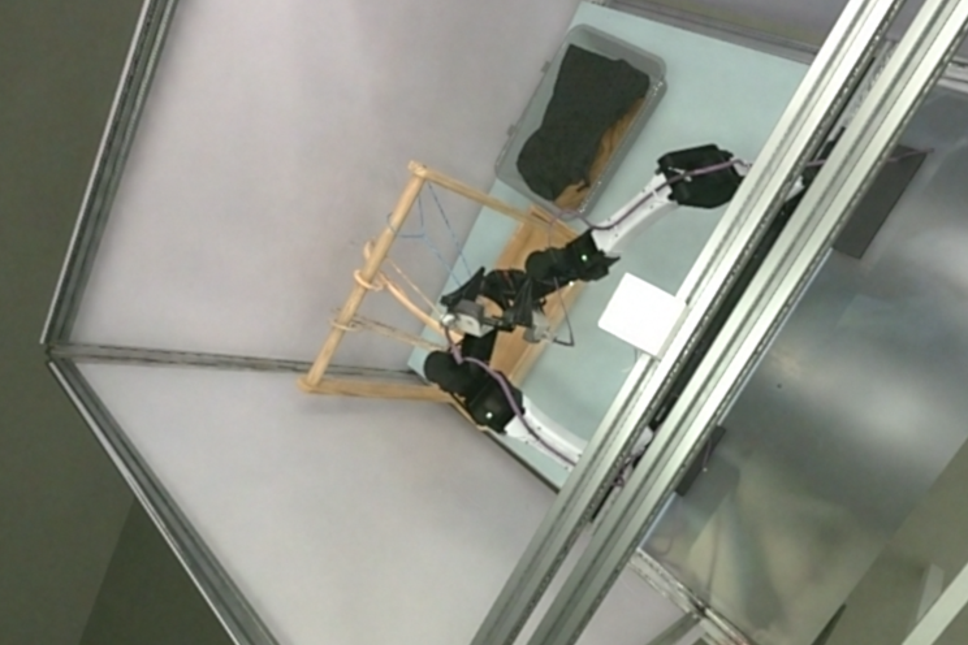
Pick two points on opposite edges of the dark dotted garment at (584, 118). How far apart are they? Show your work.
Physical size ~ 35.9 cm
Edges: (547, 200), (611, 60)
Apparent size = sqrt((611 - 547)**2 + (200 - 60)**2) = 154 px
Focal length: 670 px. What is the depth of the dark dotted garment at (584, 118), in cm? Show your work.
Depth = focal length * physical size / apparent size = 670 * 35.9 / 154 = 156.2 cm
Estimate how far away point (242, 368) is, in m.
1.559
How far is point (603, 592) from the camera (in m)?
0.595
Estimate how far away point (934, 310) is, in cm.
127.4
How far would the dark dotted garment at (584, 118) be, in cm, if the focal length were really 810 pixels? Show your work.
Depth = focal length * physical size / apparent size = 810 * 35.9 / 154 = 188.8 cm
